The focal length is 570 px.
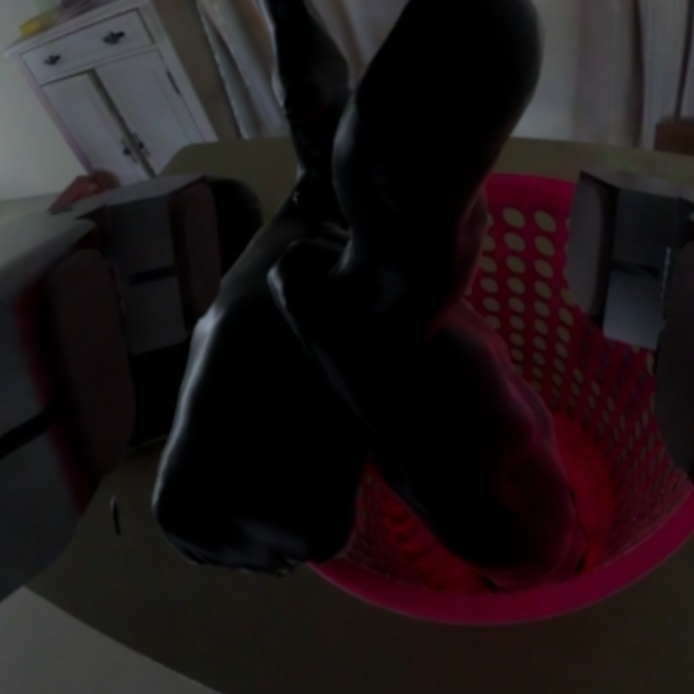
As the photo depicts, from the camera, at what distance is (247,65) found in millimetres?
1536

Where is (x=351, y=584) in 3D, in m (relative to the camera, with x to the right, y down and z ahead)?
(0.001, 0.100, 0.227)

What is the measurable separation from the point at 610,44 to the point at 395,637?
1.522m

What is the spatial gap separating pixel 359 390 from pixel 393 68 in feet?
0.351

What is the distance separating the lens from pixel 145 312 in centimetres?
11.7

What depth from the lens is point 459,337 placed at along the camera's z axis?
9.11 inches

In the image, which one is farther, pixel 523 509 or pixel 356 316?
pixel 523 509

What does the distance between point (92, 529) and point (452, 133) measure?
0.592m

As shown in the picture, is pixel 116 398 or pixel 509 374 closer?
pixel 116 398

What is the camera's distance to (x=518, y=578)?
10.23 inches

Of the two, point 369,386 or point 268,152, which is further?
point 268,152

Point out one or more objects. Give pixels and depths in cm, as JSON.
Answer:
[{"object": "cabinet drawer", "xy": [116, 30], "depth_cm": 138.0}, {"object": "tied black bag", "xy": [404, 216], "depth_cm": 15.8}, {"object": "pink wastebasket", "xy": [462, 598], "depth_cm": 21.1}]

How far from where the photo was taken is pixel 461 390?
8.68 inches

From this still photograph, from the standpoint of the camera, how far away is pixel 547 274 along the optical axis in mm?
616

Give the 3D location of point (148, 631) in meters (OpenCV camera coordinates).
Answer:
(-0.201, 0.274, 0.490)

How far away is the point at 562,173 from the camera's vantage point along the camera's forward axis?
713mm

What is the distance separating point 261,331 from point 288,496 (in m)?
0.061

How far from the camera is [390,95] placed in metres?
0.139
